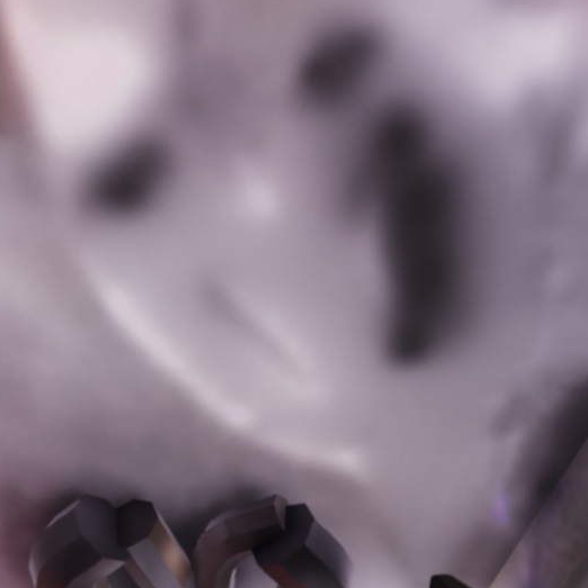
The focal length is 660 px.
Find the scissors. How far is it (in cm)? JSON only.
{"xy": [270, 533], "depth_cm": 11.5}
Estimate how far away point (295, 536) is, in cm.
11.1
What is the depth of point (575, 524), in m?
0.12
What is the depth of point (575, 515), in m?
0.12
